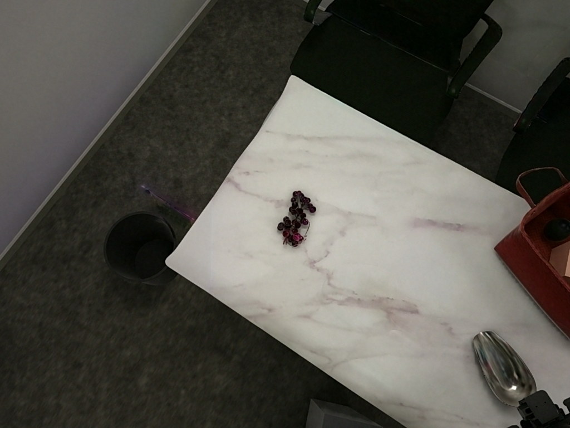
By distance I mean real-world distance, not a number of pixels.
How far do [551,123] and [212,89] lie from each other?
1.366 meters

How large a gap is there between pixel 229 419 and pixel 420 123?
1262 mm

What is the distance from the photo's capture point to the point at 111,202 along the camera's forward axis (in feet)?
6.964

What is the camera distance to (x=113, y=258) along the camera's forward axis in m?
1.838

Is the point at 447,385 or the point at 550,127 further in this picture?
the point at 550,127

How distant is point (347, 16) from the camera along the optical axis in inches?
73.80

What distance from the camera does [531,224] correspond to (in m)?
1.336

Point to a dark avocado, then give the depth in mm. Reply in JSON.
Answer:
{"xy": [561, 231], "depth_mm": 1243}

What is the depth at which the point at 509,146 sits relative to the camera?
5.677 feet

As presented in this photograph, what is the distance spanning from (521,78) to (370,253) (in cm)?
118.3

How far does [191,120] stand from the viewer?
7.323 ft

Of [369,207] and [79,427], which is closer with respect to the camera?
[369,207]

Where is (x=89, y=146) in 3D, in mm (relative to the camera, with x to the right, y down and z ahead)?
(-817, -282, 2134)

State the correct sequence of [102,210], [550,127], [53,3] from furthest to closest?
1. [102,210]
2. [550,127]
3. [53,3]

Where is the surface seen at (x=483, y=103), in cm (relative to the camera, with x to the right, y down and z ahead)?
(87.4, -48.6, 225.0)

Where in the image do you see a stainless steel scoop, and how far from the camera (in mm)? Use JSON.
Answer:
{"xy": [496, 353], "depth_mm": 1238}

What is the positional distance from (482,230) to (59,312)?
1580mm

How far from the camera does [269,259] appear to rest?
1.315 m

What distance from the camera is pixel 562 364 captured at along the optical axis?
1237 mm
